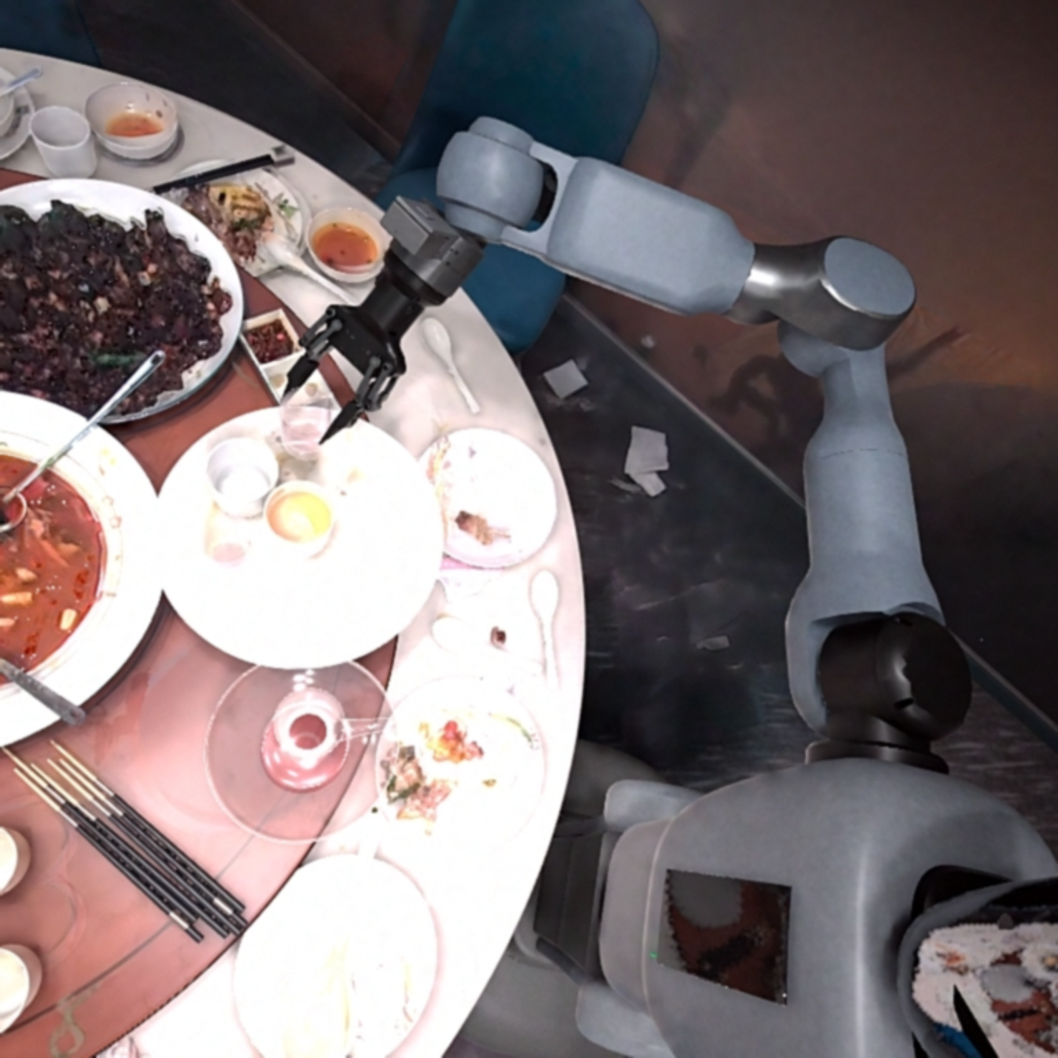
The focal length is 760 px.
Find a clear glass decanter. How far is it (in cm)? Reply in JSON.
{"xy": [283, 734], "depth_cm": 66.2}
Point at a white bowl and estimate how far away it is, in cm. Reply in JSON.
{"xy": [150, 131], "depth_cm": 112.8}
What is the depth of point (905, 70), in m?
1.284
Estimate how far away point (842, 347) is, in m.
0.715
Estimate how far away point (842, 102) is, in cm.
137.8
